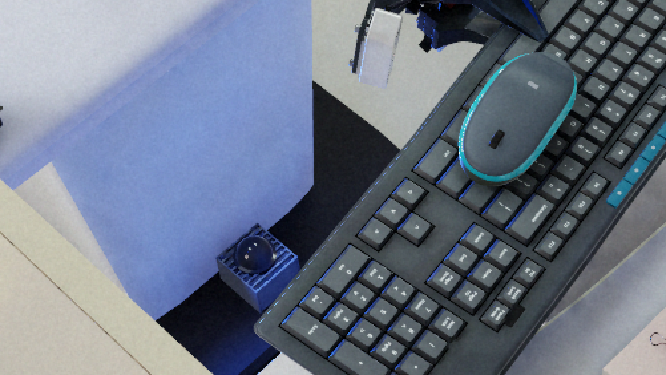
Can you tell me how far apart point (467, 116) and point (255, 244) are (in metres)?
0.817

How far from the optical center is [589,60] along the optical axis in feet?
3.697

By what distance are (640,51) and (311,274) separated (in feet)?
0.970

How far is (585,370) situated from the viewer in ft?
3.537

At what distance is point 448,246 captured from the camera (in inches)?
41.56

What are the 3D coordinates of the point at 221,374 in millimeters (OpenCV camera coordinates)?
(-130, 218, 1853)

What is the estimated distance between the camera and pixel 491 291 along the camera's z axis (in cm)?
104.0

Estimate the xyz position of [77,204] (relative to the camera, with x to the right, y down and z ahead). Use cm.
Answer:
(-26.5, 1.7, 164.9)

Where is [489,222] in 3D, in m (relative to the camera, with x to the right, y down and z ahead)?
(0.105, 0.024, 1.065)

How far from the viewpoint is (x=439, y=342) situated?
1.018 metres

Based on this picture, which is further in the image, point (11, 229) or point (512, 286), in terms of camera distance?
point (512, 286)

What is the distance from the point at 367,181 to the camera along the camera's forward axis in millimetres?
1993

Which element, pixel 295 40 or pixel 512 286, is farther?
pixel 295 40

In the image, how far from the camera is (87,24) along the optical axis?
136.2cm

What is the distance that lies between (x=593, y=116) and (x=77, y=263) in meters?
0.567

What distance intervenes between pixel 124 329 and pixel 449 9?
62.4 centimetres

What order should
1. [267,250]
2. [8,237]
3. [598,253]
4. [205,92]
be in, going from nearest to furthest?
[8,237]
[598,253]
[205,92]
[267,250]

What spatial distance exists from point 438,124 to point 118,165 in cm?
62.3

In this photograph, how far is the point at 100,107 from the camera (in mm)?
1339

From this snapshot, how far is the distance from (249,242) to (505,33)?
0.781m

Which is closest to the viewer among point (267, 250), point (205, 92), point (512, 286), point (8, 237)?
point (8, 237)

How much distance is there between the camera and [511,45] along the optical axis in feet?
3.716
